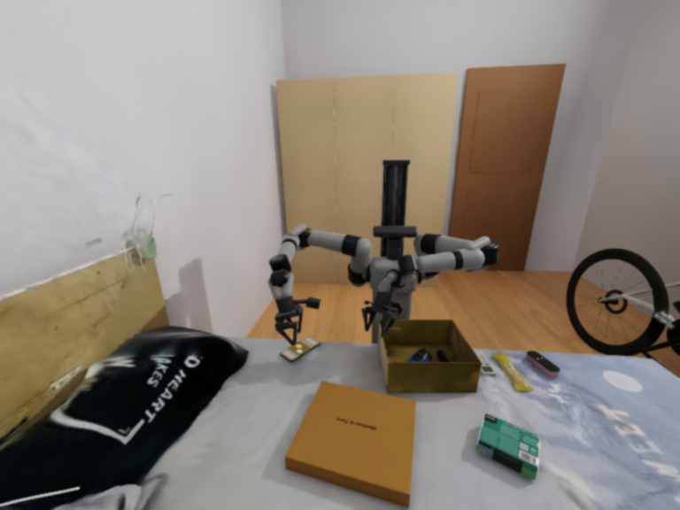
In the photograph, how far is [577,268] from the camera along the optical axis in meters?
2.092

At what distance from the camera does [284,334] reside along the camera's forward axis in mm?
880

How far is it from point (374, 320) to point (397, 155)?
1728mm

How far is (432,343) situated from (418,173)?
180.9 cm

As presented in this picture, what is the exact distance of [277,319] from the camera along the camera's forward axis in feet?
2.891

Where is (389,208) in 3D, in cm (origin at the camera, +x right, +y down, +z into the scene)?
(21.4, -20.3, 125.4)

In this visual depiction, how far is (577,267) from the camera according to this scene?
209.2 cm

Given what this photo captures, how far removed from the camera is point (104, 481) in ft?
2.081

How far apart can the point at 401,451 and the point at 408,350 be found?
44.6cm

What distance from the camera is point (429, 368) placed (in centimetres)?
87.4

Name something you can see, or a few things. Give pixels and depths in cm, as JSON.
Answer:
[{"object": "black pillow", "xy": [176, 379], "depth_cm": 85.2}, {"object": "black pink rounded block", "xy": [541, 364], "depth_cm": 98.2}, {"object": "yellow snack packet", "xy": [505, 361], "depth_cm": 101.3}, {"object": "green white package", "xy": [518, 444], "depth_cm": 69.3}, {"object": "smartphone", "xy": [304, 343], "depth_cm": 113.7}, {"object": "brown box lid", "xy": [368, 455], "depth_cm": 67.3}]

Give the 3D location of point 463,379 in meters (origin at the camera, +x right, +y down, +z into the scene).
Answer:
(0.380, 0.383, 0.884)

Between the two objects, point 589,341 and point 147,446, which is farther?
point 589,341

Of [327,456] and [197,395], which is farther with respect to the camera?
[197,395]

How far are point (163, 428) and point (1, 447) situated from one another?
30.5 cm

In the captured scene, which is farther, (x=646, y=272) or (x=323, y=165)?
(x=323, y=165)

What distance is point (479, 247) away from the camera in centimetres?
95.5

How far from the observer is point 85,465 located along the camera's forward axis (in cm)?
63.7
